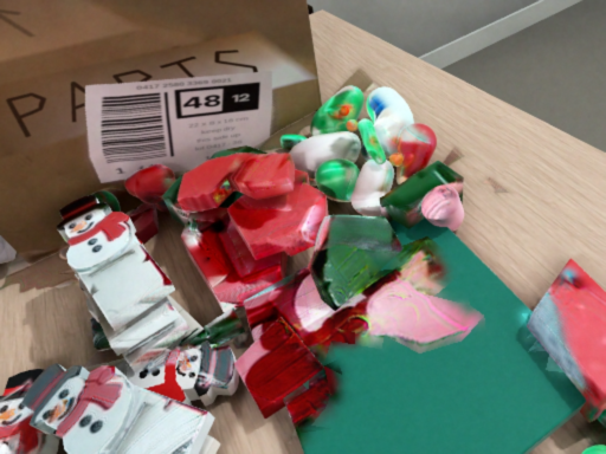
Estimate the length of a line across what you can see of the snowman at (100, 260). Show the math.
Real span ≈ 3.1 cm
Edges: (78, 276), (135, 237)
Span in pixels = √((135 − 78)² + (276 − 237)²) = 69 px
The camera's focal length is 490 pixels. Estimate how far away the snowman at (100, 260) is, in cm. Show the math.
Depth = focal length × real span / span in pixels = 490 × 3.1 / 69 = 22.0 cm
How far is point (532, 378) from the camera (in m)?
0.195
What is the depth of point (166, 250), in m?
0.291
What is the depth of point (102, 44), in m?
0.250
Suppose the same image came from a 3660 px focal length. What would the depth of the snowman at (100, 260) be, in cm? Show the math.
Depth = focal length × real span / span in pixels = 3660 × 3.1 / 69 = 164.4 cm
